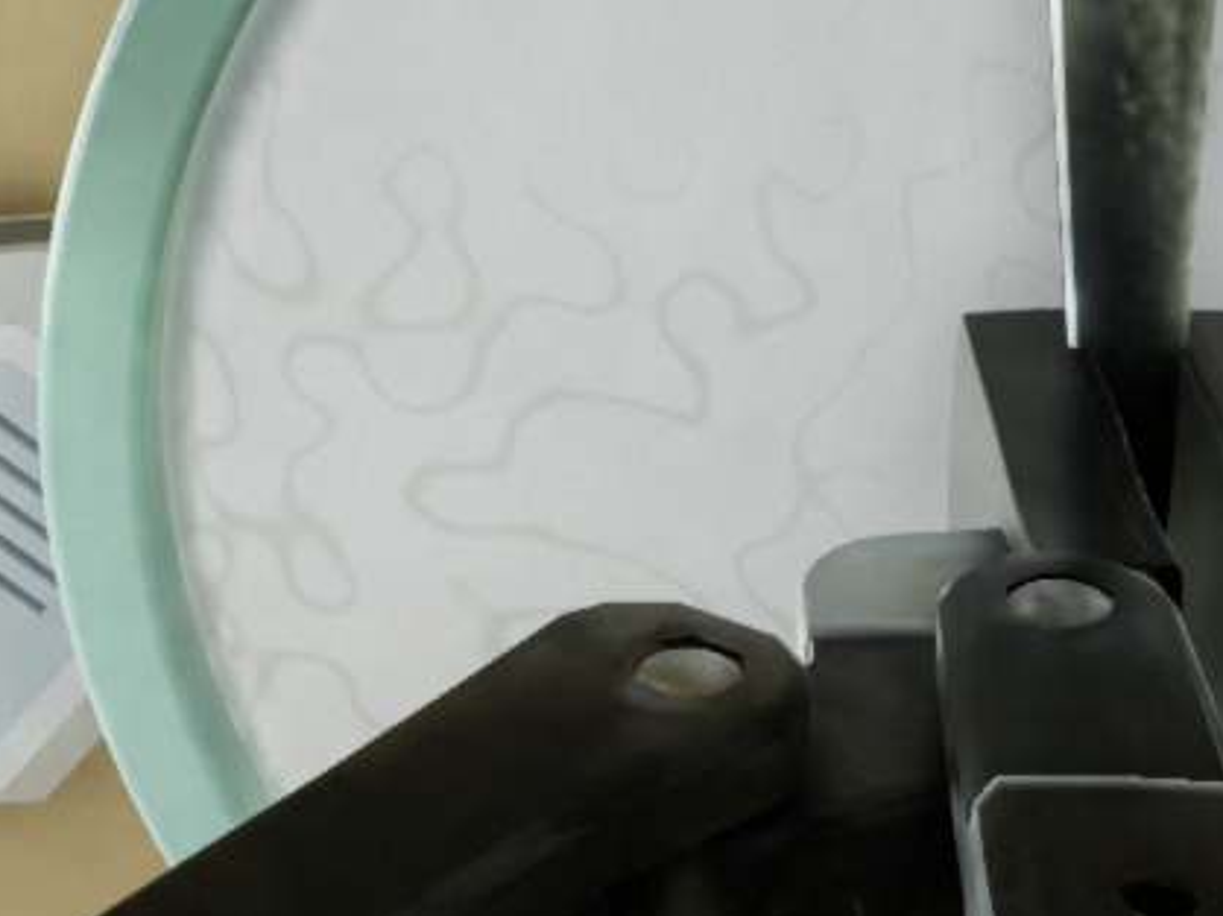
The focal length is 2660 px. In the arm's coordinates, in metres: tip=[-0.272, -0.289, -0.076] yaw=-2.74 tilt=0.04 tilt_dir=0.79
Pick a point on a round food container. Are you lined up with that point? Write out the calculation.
Round food container: pixel (138, 648)
Spot straight below the gripper: (1063, 342)
Error right in the picture ≈ -0.067 m
Error up in the picture ≈ -0.026 m
Picture right, in the arm's axes = (cos(yaw), sin(yaw)) = (cos(-2.74), sin(-2.74)) = (-0.920, -0.391)
Picture up, in the arm's axes = (-sin(yaw), cos(yaw)) = (0.391, -0.920)
Move = error right × picture right + error up × picture up = -0.067 × (-0.920, -0.391) + (-0.026) × (0.391, -0.920) = (0.051, 0.050) m
Target = tip + move = (-0.272, -0.289) + (0.051, 0.050) = (-0.221, -0.239) m
Distance to move = √(0.051² + 0.050²) = 0.071 m
Lined up (within 0.02 m)? 0.071 ≥ 0.02, so no
